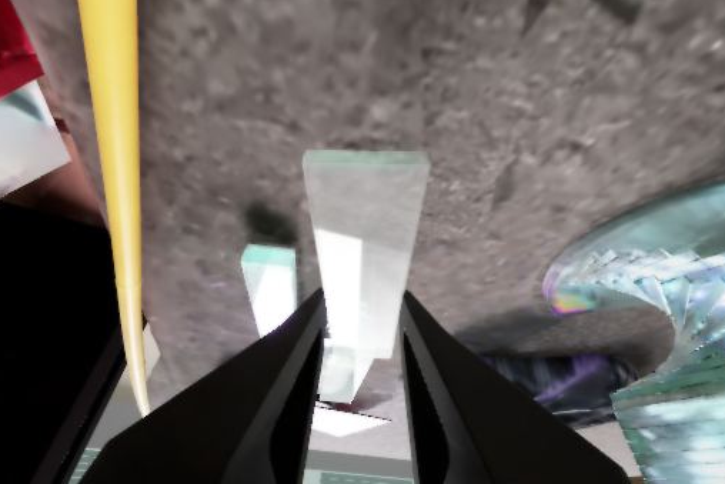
1. Could you work out how far sideways the hand needs to shift to line up with the long yellow rod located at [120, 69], in m?
Left 0.086 m.
2. Along the gripper's pointing direction, how far is the fingertip plane from the long yellow rod, in m?
0.025 m.
3. Find how much the long yellow rod is above or below the end effector axis, per the wrist camera. Report lengths in m.
Up 0.080 m.
